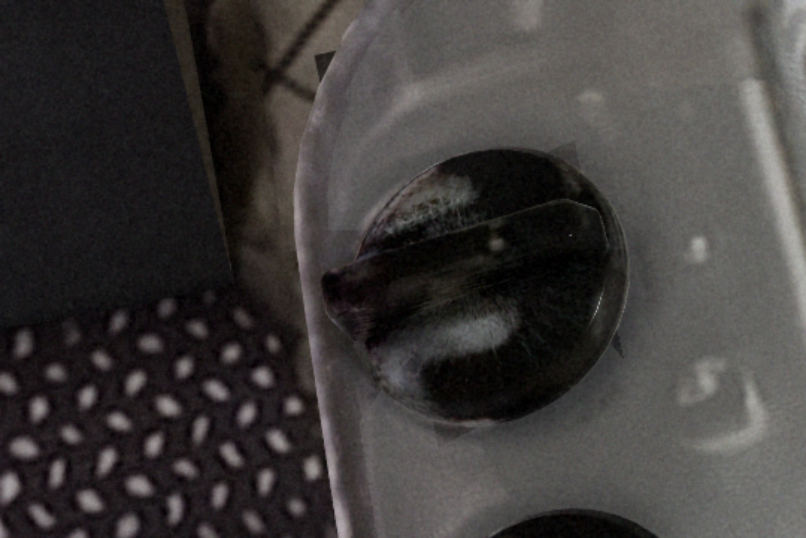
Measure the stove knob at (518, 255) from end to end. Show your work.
True size ~ 4.6 cm
Endpoints: (384, 391), (593, 181)
Size in the image = sqrt((593 - 384)**2 + (391 - 181)**2) = 296 px
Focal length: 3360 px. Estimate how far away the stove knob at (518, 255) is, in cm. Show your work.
Distance from the camera = focal length * true size / size in the image = 3360 * 4.6 / 296 = 52.2 cm
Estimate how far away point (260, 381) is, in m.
1.483
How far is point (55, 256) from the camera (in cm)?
145.0
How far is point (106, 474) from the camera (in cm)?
146.8
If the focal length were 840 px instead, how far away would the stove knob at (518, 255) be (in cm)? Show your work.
Distance from the camera = focal length * true size / size in the image = 840 * 4.6 / 296 = 13.1 cm
